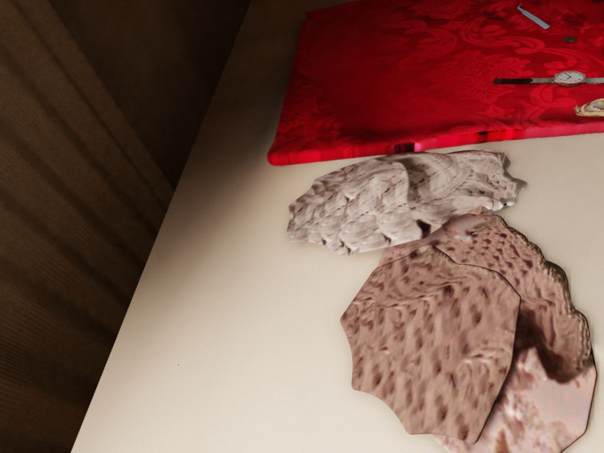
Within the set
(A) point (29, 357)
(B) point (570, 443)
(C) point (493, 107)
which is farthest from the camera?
(C) point (493, 107)

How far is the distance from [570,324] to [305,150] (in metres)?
0.382

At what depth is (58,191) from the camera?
505mm

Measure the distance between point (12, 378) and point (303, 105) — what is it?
603 mm

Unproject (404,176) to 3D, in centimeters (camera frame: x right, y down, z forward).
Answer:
(12.6, -6.2, 40.9)

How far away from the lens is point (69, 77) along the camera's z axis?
573 millimetres

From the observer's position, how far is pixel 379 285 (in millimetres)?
330

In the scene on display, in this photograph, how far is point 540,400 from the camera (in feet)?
0.825

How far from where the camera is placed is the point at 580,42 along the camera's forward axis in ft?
1.911

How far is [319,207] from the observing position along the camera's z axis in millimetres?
427

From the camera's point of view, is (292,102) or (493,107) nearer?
(493,107)

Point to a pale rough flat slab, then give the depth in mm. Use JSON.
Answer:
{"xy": [414, 187], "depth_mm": 397}

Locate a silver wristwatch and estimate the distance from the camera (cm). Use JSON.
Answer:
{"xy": [580, 79], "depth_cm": 49.2}

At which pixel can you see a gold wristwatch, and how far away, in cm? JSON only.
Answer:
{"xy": [597, 105], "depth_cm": 43.3}

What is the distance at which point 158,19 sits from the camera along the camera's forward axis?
39.75 inches

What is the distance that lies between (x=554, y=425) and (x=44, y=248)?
1.989 feet

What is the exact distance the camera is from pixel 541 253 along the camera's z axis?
33.5 centimetres

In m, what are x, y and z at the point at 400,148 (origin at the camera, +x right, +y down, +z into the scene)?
(0.142, -0.112, 0.477)

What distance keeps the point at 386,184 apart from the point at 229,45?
5.242ft

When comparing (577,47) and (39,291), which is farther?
(577,47)
